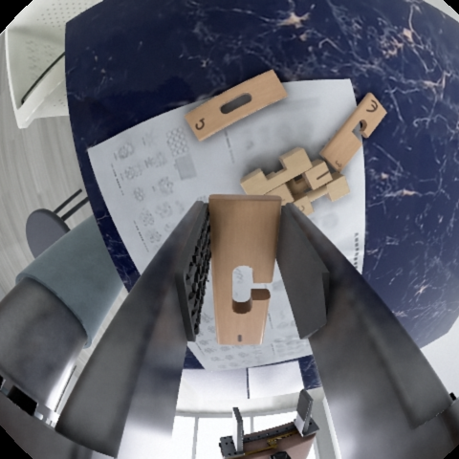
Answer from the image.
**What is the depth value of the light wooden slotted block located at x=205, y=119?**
It's roughly 16.7cm from the lens.

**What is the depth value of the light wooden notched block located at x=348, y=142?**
It's roughly 17.5cm from the lens.

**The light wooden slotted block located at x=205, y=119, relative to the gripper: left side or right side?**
Easy: left.

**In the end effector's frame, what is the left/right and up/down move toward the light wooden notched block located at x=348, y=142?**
10.6cm to the right and 4.4cm up to line up with the light wooden notched block located at x=348, y=142.

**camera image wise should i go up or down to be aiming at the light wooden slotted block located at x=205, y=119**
Shift up.

